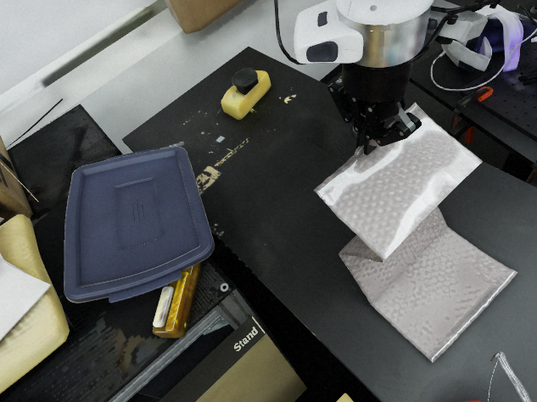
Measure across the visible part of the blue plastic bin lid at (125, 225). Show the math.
Actual size ≈ 26.1 cm
Edges: (64, 244), (202, 203)
Size in pixels = √((202 − 64)² + (244 − 203)²) = 144 px
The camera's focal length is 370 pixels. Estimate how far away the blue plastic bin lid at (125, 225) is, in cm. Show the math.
Depth = focal length × actual size ÷ size in pixels = 370 × 26.1 ÷ 144 = 67.1 cm
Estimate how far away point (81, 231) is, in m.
0.70
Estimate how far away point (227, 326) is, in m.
0.96
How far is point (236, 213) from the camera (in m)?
0.83
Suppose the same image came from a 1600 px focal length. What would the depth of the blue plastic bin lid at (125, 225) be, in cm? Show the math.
Depth = focal length × actual size ÷ size in pixels = 1600 × 26.1 ÷ 144 = 290.0 cm
